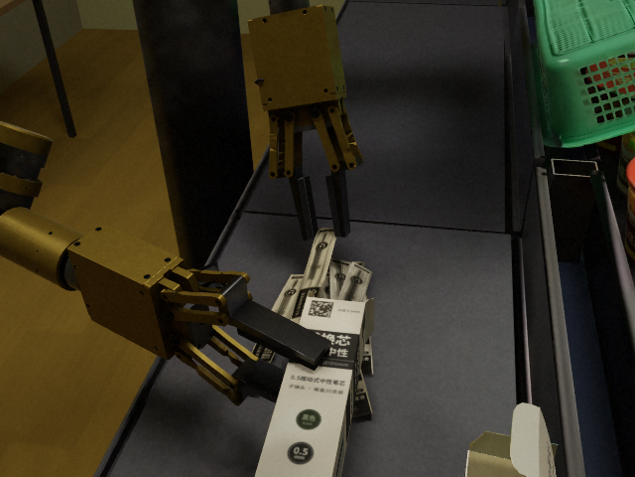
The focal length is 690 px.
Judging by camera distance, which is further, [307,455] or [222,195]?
[222,195]

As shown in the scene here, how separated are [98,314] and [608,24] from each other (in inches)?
25.77

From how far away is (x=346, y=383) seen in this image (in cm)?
46.3

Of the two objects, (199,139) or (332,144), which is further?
(199,139)

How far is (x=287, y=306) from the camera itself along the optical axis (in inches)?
28.82

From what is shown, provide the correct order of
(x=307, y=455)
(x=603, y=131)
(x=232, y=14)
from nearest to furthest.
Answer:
(x=307, y=455) → (x=603, y=131) → (x=232, y=14)

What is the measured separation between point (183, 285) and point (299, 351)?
0.121 m

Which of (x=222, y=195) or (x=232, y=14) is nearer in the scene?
(x=232, y=14)

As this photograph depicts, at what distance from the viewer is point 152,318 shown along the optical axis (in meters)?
0.543

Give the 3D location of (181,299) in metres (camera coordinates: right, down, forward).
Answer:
(-0.101, 0.045, 0.511)

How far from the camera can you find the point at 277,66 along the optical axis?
2.324 ft

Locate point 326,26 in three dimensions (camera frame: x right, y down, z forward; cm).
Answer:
(0.9, -21.1, 68.7)

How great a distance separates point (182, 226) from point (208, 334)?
61.2cm

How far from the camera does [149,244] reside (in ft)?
1.834

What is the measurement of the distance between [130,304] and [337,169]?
10.68 inches

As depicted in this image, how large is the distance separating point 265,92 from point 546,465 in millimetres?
497

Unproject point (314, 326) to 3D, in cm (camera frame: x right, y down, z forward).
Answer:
(-0.3, 6.4, 50.6)

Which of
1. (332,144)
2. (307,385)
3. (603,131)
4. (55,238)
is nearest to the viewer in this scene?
(307,385)

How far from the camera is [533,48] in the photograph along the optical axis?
1103 millimetres

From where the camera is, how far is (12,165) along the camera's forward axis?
2.095 ft

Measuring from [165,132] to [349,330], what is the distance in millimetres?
642

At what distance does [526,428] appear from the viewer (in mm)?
332

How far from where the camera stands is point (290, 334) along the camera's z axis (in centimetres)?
48.2
